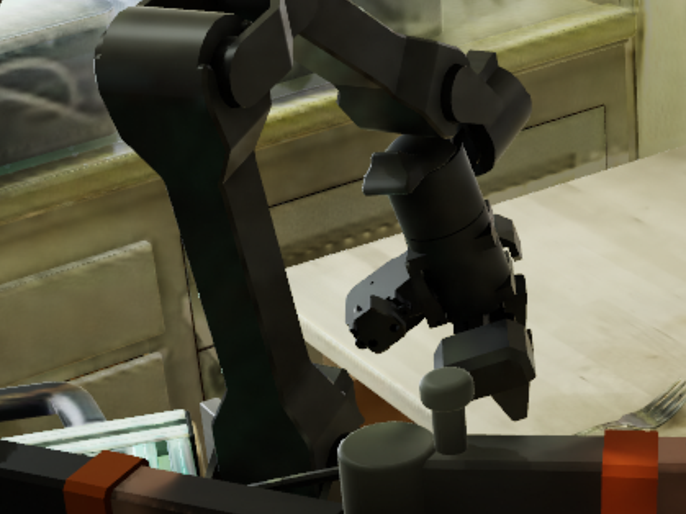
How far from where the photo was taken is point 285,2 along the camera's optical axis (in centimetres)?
103.3

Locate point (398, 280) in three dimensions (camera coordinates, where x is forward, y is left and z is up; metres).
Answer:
(1.278, -0.036, -0.016)

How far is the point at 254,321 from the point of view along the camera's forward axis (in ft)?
3.489

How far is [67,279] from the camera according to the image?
79.27 inches

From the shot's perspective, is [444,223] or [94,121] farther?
[94,121]

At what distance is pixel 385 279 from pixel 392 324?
0.104 ft

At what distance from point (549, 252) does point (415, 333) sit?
17.9cm

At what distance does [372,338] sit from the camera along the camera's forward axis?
1266mm

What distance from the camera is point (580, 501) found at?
569 millimetres

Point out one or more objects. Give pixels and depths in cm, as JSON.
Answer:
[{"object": "silver fork", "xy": [650, 416], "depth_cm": 139.9}]

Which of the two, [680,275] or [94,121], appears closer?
[680,275]

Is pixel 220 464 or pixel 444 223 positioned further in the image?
pixel 444 223

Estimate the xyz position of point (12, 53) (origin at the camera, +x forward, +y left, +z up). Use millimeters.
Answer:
(2001, 335, 207)

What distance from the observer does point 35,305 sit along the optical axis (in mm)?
2004

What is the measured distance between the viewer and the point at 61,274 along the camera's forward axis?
200.8cm

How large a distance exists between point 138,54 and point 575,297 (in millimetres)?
695

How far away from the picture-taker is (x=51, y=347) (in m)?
2.029

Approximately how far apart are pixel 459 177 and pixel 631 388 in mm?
293
